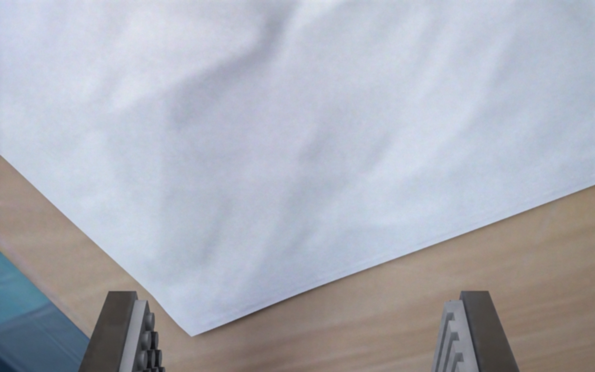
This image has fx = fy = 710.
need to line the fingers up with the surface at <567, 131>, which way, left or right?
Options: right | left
right
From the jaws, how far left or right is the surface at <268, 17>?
0.3 inches to the left.
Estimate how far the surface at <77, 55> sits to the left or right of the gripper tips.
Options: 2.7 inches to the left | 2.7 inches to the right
2.7 inches to the left
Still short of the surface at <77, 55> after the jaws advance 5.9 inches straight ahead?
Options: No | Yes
No
